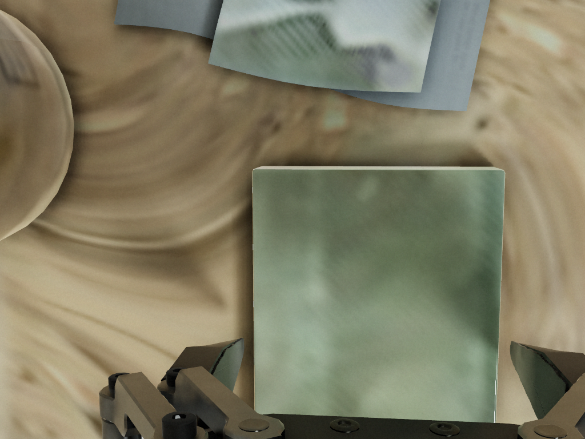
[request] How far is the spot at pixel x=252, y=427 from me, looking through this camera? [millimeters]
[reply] Around 123 mm.
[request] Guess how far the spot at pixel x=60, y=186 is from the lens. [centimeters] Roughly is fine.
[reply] Around 25 cm.
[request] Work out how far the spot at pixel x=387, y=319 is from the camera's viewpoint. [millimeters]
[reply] Around 226 mm.
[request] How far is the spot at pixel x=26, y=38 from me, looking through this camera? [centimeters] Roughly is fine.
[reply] Around 22 cm.
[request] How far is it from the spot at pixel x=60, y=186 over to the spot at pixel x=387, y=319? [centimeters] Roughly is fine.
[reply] Around 13 cm.
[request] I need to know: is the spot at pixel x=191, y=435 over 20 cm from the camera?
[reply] No.
